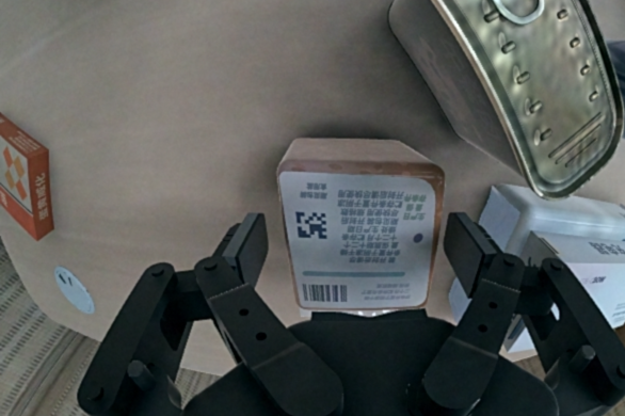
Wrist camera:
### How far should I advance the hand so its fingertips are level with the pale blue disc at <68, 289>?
The pale blue disc at <68, 289>: 3.4 centimetres.

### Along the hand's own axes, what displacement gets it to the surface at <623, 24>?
In the end effector's own frame, reaching the surface at <623, 24> takes a move of 21.3 centimetres to the right, 14.1 centimetres up and 3.7 centimetres forward.

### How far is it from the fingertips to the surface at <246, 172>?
7.5 centimetres, roughly.

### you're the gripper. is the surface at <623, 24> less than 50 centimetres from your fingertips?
yes

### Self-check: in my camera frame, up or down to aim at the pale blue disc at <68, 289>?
Down, in its own frame.

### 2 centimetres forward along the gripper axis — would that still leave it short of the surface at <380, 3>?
yes

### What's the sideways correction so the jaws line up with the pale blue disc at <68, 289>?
Best guess: 33.5 centimetres to the left.

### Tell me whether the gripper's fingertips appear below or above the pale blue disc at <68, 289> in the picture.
In the picture, the gripper's fingertips are above the pale blue disc at <68, 289>.

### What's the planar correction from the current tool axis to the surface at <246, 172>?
The alignment correction needed for the surface at <246, 172> in the gripper frame is 6.4 centimetres to the left and 1.4 centimetres up.

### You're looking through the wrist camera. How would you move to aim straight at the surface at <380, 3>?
Shift it 1.3 centimetres to the right and 10.9 centimetres up.

